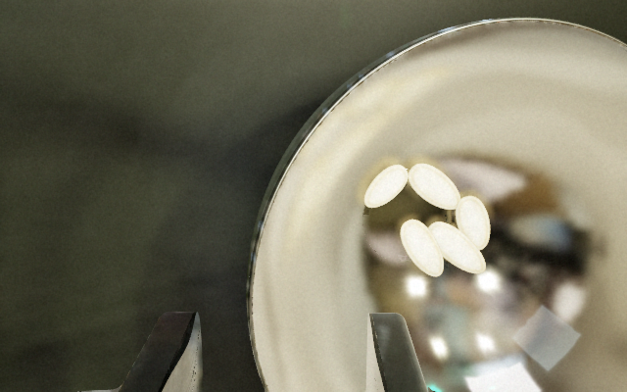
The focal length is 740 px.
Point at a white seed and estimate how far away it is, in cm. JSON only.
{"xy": [424, 258], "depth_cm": 23.0}
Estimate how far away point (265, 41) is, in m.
0.207
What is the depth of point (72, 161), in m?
0.201
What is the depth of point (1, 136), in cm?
19.5
